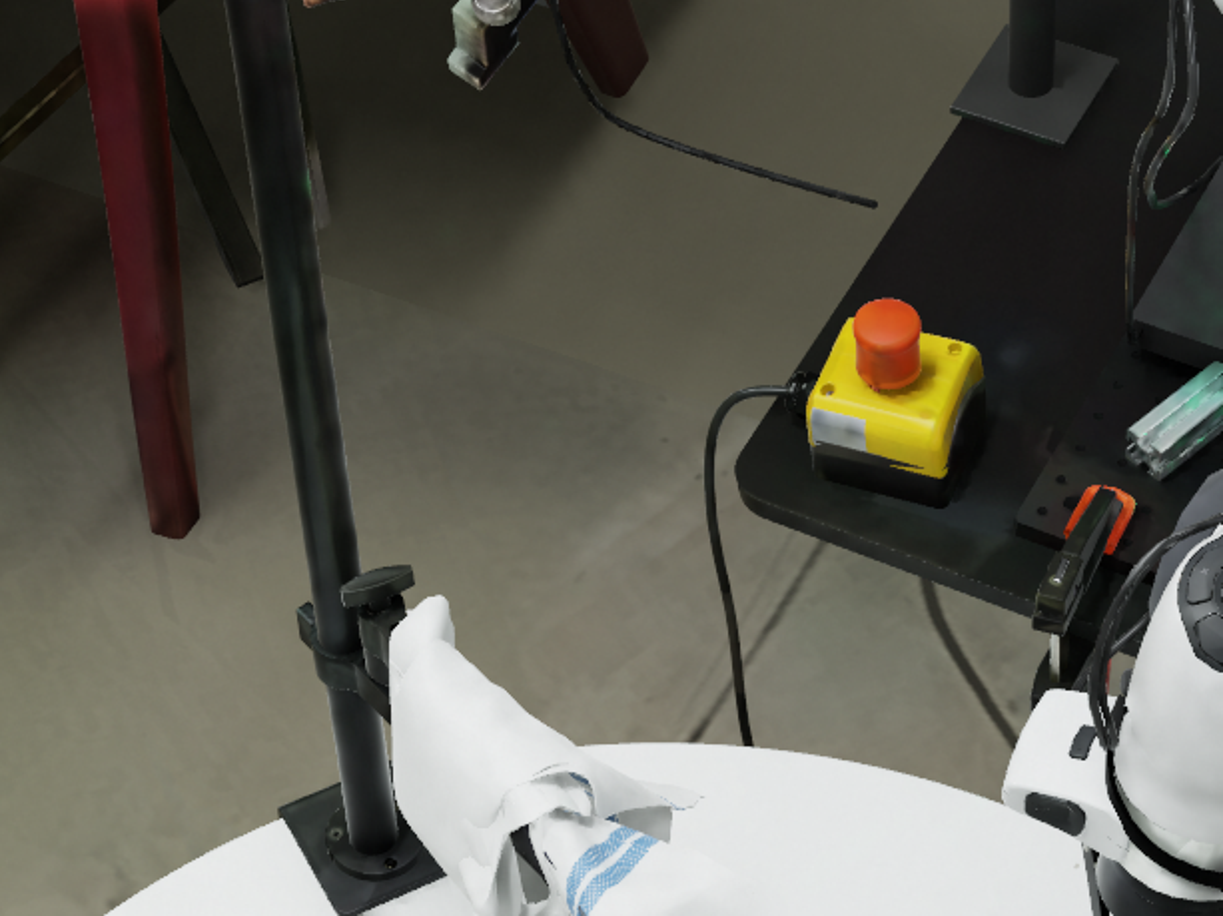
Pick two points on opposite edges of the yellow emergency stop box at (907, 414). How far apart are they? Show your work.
Physical span: about 11.0 cm
Edge pixels: (788, 384), (980, 433)
Span in pixels = sqrt((980 - 788)^2 + (433 - 384)^2) = 198 px
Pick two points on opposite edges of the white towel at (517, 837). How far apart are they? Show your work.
Physical span: about 9.3 cm
Edge pixels: (469, 901), (584, 752)
Span in pixels = sqrt((584 - 469)^2 + (901 - 752)^2) = 188 px
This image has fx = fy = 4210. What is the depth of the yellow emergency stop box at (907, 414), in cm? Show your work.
Distance from the camera = focal length * physical span / span in pixels = 4210 * 11.0 / 198 = 233.9 cm
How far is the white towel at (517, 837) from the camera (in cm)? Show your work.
Distance from the camera = focal length * physical span / span in pixels = 4210 * 9.3 / 188 = 208.3 cm
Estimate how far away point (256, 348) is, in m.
3.55
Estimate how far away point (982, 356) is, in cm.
240.0
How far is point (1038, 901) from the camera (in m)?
2.29
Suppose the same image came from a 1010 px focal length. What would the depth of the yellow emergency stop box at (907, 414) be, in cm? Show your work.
Distance from the camera = focal length * physical span / span in pixels = 1010 * 11.0 / 198 = 56.1 cm
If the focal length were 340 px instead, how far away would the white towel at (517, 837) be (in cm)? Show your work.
Distance from the camera = focal length * physical span / span in pixels = 340 * 9.3 / 188 = 16.8 cm
